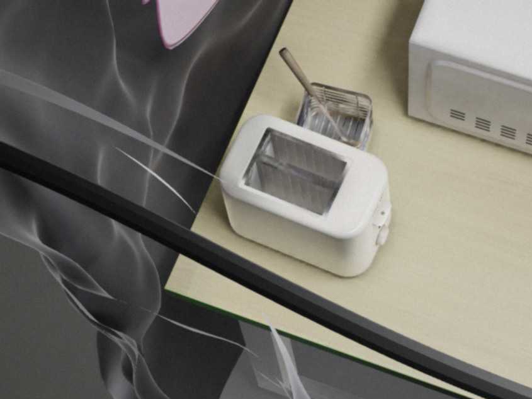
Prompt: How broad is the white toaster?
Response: 25 centimeters

